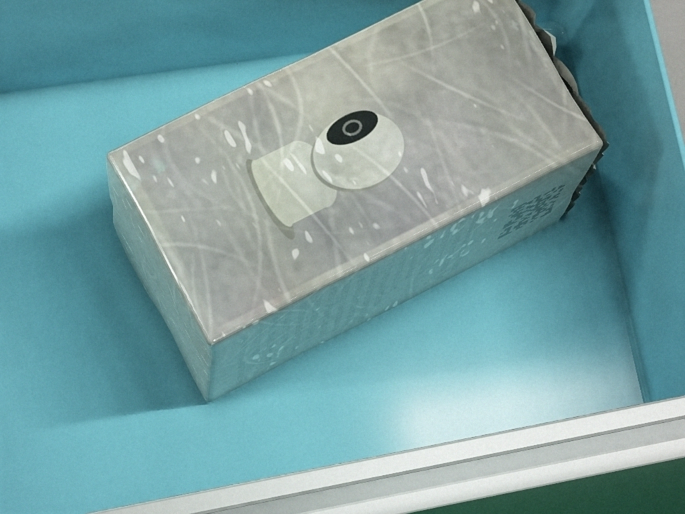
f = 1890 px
distance from camera to pixel (14,99) - 794 millimetres
estimated depth of the grey box at (255,212) - 690 millimetres
pixel (643,219) depth value - 757 millimetres
pixel (410,257) depth (from camera) - 711 millimetres
